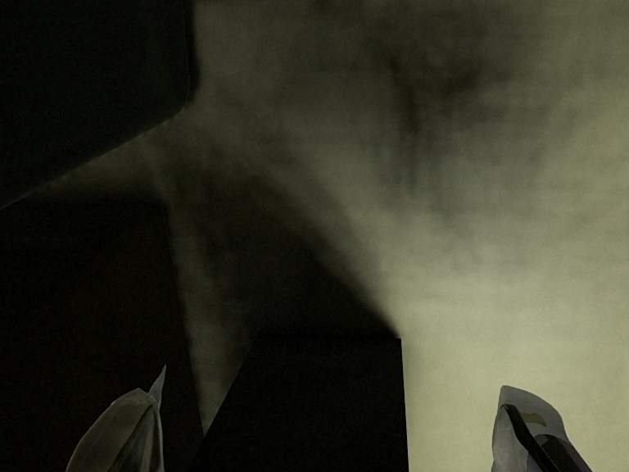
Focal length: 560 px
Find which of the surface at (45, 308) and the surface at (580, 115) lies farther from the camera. Farther: the surface at (580, 115)
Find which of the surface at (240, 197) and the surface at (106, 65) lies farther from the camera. Farther: the surface at (240, 197)
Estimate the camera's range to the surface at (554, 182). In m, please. The depth is 0.148 m.
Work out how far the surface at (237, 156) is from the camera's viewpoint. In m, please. Depth: 0.155 m.
